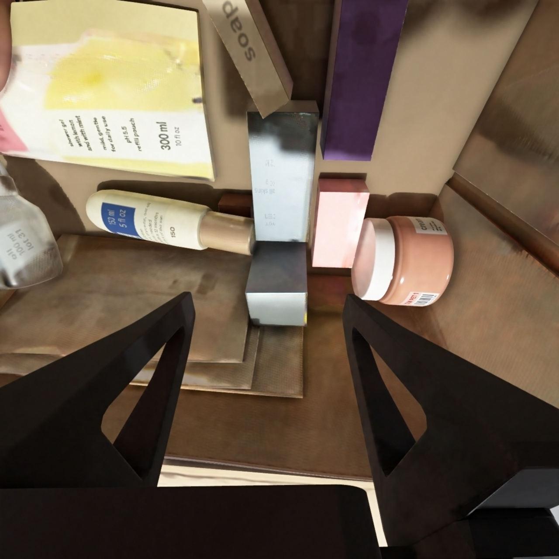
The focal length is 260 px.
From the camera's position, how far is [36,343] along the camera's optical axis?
0.745 ft

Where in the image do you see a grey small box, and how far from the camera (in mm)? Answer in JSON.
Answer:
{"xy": [285, 307], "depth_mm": 228}

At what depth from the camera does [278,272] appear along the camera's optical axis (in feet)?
0.77

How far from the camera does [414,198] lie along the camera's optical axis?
27.0 cm

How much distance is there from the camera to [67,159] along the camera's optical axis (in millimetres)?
250

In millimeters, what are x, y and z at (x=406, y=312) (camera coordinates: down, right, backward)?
(38, 147, -298)

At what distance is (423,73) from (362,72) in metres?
0.07

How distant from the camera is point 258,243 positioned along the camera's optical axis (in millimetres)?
274

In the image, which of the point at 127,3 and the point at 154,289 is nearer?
the point at 127,3

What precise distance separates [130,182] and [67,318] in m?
0.15

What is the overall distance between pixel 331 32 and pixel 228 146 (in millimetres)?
118

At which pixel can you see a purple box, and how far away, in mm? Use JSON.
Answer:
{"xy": [347, 113], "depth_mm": 184}

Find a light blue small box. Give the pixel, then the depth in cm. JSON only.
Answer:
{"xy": [293, 142], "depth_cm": 19.2}

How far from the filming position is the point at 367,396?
0.304 feet

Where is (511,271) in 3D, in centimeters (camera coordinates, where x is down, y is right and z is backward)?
(-0.5, 15.8, -17.6)

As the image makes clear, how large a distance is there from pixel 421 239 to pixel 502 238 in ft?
0.18

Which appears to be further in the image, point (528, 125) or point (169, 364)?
point (528, 125)

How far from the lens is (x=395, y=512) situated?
73 mm

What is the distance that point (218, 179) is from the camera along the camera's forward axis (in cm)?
26.9

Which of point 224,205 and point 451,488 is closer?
point 451,488
